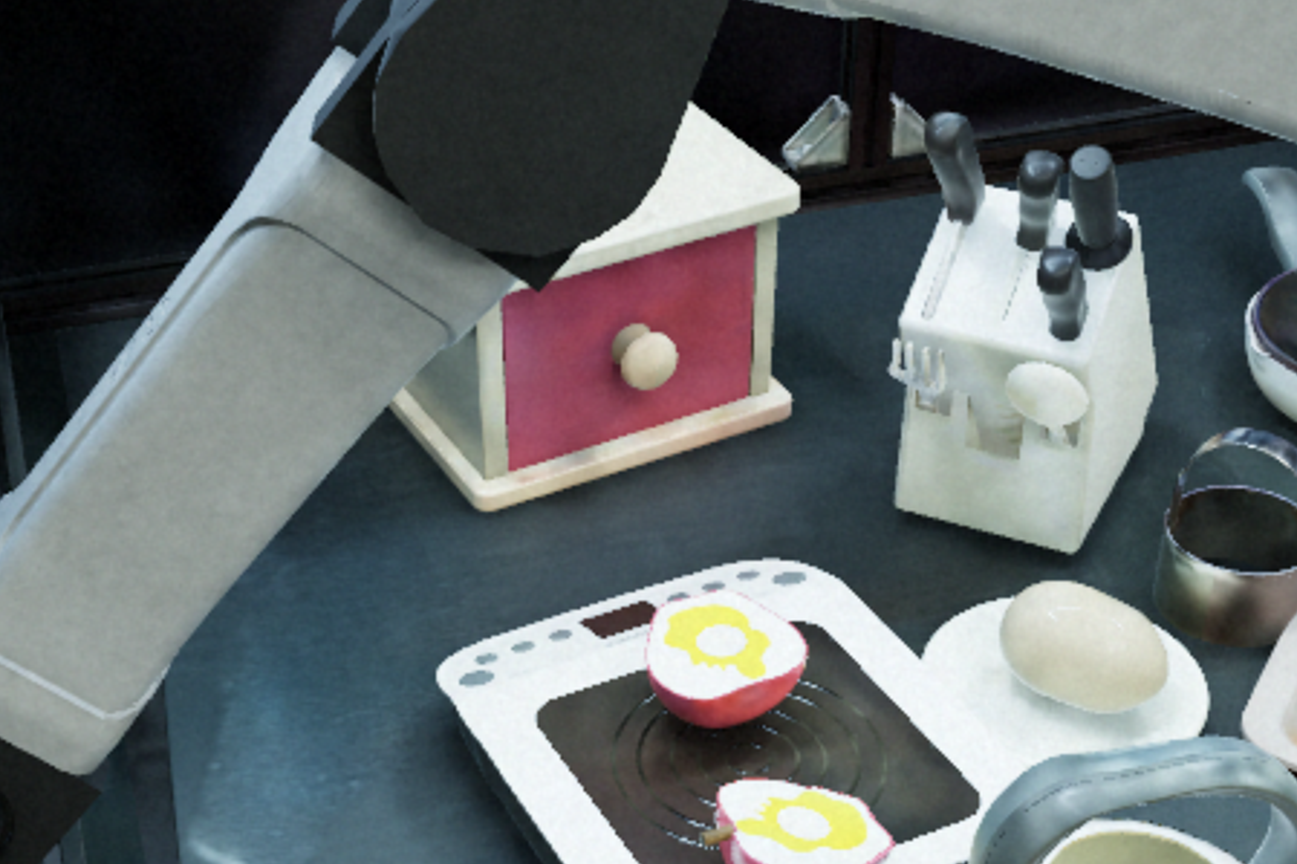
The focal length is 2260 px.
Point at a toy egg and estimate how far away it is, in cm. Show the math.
Location: (1067, 640)
Endpoints: (1002, 615), (1166, 681)
Apparent span = sqrt((1166 - 1002)^2 + (681 - 615)^2) = 177 px
Physical span ≈ 6.0 cm
Distance = focal length * physical span / apparent span = 2260 * 6.0 / 177 = 76.6 cm
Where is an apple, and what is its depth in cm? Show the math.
Location: (740, 674)
Endpoints: (647, 677), (802, 638)
Apparent span = sqrt((802 - 647)^2 + (677 - 638)^2) = 160 px
Physical span ≈ 5.4 cm
Distance = focal length * physical span / apparent span = 2260 * 5.4 / 160 = 76.3 cm
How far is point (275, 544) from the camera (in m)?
0.911
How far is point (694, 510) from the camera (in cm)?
91.8
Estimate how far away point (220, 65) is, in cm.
102.3
